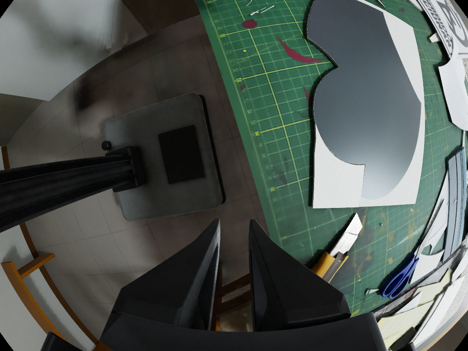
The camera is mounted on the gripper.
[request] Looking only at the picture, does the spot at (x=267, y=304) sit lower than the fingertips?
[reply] Yes
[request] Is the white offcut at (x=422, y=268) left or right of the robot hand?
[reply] Right
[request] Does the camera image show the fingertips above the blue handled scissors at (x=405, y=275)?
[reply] Yes
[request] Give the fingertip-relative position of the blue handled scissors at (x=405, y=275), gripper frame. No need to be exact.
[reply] Right 0.24m, down 0.12m and forward 0.01m
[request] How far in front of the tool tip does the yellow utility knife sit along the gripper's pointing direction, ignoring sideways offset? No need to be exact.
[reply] Approximately 0.03m
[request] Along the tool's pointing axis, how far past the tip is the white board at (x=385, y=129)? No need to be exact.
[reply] Approximately 0.07m
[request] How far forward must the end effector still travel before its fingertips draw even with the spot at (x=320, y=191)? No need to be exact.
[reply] Approximately 0.05m
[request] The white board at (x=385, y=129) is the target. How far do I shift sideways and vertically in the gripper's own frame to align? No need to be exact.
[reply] Right 0.15m and up 0.05m
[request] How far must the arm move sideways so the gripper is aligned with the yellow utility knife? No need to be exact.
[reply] Right 0.11m
